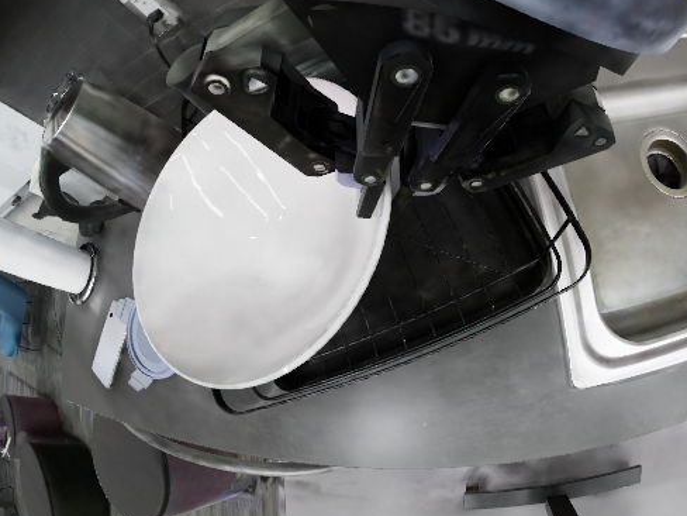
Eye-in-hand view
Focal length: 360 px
distance camera point (639,241)
Reply in plain English.
=> It's 382 mm away.
whats closer to the camera the steel kettle near (83,137) or point (248,371)
Reply in plain English.
=> Point (248,371), by the look of it.
Which one is deeper in the image, point (511,157) or point (327,461)? Reply in plain English.
=> Point (327,461) is the farther one.
Estimate the extra distance from the camera to point (317,494) compared with point (413,51). Reply in plain English.
=> Point (317,494) is farther by 1096 mm.
Compute the depth of the black dish rack near (486,248) in camera coordinates. Reply in plain English.
=> Depth: 331 mm.
From where this photo was taken, how far away is point (582,295)? Reply in plain English.
=> Roughly 294 mm.
